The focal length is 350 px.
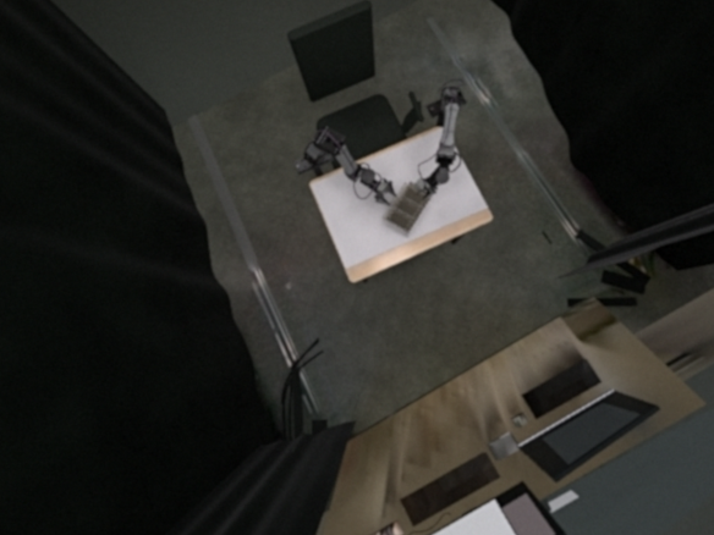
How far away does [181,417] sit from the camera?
62.60 inches

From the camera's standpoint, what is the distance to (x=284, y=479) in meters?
1.568

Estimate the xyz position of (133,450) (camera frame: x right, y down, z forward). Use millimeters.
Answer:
(-776, 628, 1290)

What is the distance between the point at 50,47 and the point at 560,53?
2.982 m

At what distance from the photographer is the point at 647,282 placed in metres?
2.305

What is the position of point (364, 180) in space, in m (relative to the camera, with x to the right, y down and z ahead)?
(0.041, -0.432, 1.683)

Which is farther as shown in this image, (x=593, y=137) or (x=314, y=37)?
(x=593, y=137)

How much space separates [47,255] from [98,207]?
1.578 feet

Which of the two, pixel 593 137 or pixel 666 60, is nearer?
pixel 666 60

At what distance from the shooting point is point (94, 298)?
136.9 centimetres

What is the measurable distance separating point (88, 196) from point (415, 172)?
1.543 metres

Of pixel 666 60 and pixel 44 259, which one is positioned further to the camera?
pixel 666 60

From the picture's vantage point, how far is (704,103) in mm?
1542

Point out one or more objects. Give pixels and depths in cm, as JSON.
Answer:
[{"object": "smoky clear drawer box", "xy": [402, 214], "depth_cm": 173.1}]

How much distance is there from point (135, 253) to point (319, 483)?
1.370 m

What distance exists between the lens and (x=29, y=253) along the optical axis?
1163 millimetres

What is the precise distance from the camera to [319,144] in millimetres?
1519

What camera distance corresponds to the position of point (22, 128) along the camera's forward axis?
1.318 meters
